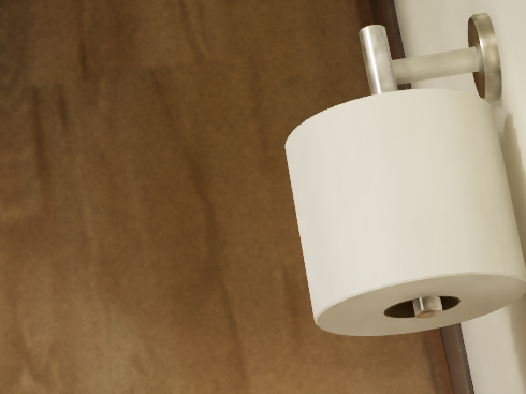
The toilet paper roll at (432, 179) appears at a camera distance of 101.9 cm.
The true width of the toilet paper roll at (432, 179) is 11.5 cm.
